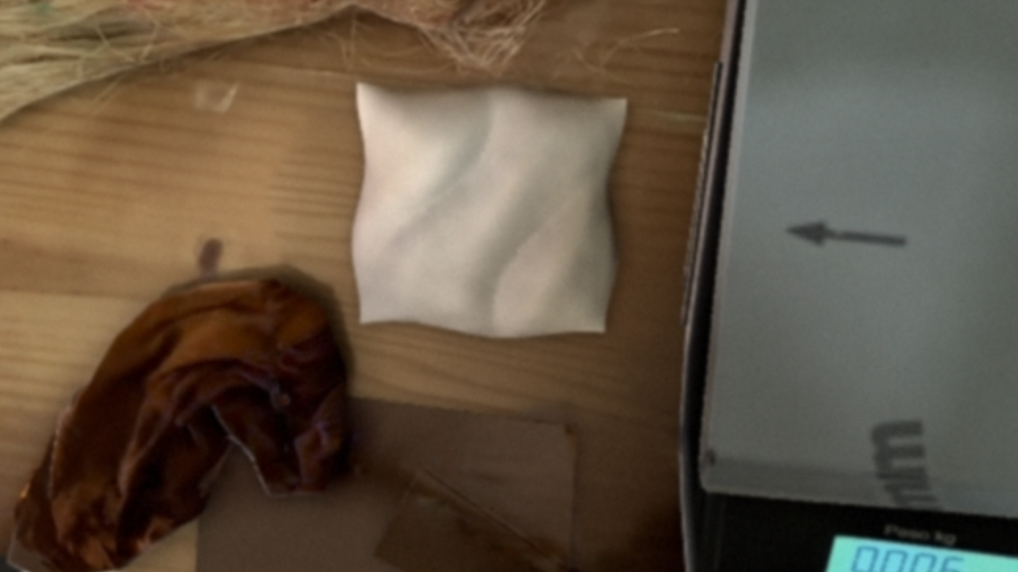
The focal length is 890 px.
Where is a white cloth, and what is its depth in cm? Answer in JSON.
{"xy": [524, 241], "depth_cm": 47.9}
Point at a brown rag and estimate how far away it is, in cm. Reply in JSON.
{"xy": [113, 483], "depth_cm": 47.8}
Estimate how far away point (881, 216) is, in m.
0.28
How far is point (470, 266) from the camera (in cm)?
47.9
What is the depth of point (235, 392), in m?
0.47
